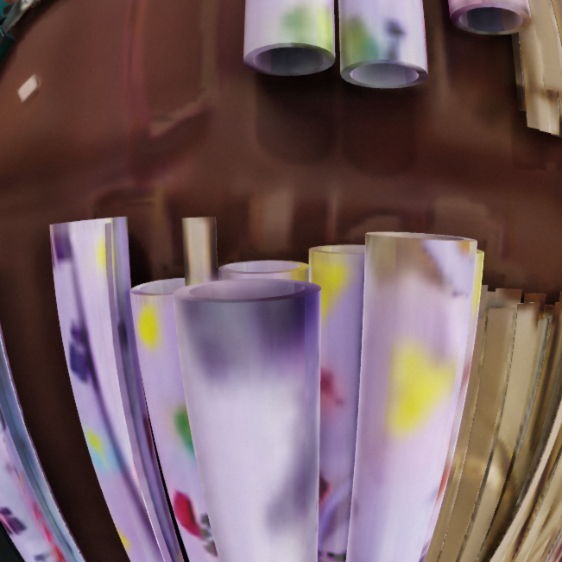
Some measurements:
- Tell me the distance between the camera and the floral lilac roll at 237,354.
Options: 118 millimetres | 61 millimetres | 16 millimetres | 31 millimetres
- 61 millimetres
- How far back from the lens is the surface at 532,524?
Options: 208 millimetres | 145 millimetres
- 145 millimetres
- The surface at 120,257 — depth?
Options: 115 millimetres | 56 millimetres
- 115 millimetres
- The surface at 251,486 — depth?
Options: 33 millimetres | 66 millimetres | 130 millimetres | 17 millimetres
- 66 millimetres
